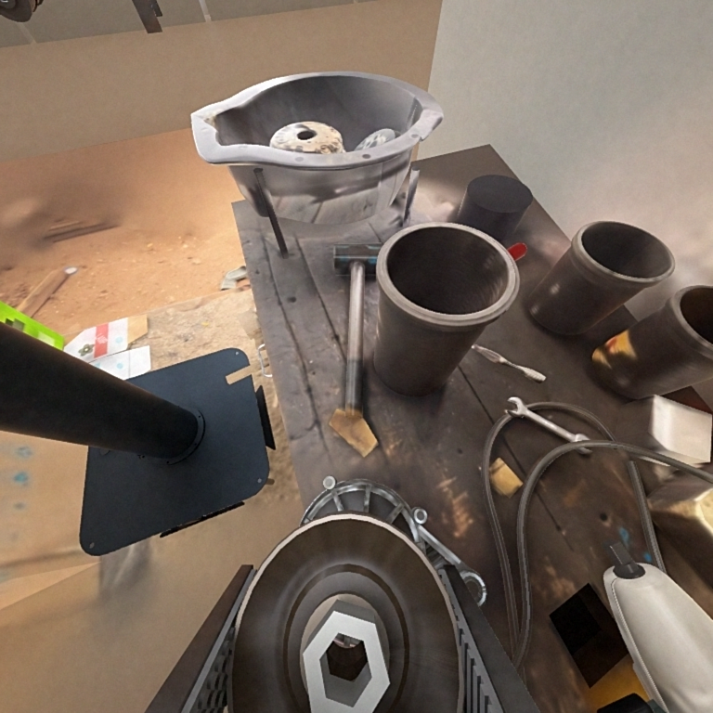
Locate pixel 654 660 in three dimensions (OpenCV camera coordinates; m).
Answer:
(0.235, 0.240, 0.208)

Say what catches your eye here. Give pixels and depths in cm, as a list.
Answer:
- small tan square [506,481]: 31.0 cm
- cylinder sleeve [464,265]: 27.7 cm
- short dark cylinder [500,216]: 45.9 cm
- grey cord [516,660]: 23.7 cm
- large grey metal container [314,185]: 36.7 cm

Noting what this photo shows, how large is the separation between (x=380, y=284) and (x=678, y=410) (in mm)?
382

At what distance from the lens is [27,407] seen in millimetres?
422

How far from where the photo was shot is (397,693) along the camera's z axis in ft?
0.27

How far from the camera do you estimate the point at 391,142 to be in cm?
33.8

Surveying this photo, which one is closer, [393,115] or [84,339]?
[393,115]

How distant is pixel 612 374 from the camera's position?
1.167 ft

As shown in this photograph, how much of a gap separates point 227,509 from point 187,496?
145 millimetres

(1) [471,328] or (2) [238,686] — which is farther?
(1) [471,328]

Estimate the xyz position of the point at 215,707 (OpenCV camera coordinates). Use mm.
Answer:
(-41, 102, 76)

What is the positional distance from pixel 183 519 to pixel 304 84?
1.04 metres

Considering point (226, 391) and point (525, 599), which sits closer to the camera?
point (525, 599)

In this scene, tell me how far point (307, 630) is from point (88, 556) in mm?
1297

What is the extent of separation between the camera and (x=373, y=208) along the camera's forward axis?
16.60 inches

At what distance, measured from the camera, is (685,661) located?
197 mm

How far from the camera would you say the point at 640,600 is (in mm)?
219

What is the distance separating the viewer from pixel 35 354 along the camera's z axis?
0.43 meters
